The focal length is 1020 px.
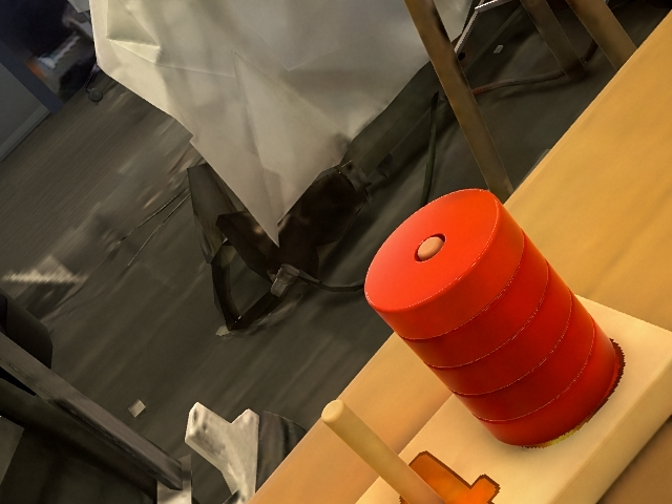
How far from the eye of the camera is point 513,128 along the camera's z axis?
6.583 ft

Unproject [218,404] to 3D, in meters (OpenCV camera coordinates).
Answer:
(-0.230, 0.300, 2.000)

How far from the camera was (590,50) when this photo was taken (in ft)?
6.43

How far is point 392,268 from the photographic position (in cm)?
23.4

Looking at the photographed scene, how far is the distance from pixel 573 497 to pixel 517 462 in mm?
17

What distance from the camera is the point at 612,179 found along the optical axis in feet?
1.04

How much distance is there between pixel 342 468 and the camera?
302 mm

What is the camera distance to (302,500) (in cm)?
30.4

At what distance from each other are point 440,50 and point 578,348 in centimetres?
141.2

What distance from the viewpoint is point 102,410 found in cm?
87.9

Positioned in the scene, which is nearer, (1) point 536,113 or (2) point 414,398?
(2) point 414,398

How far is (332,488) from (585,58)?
1.82m

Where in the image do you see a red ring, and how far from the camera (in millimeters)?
[494, 376], 226 millimeters

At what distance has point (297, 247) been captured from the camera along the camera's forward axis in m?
2.08

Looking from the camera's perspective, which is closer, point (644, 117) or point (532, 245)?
point (532, 245)

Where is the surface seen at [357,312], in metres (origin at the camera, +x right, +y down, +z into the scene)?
(0.040, 0.113, 1.902)

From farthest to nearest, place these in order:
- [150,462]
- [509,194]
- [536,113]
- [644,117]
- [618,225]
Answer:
[536,113]
[509,194]
[150,462]
[644,117]
[618,225]

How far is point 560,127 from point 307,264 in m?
0.57
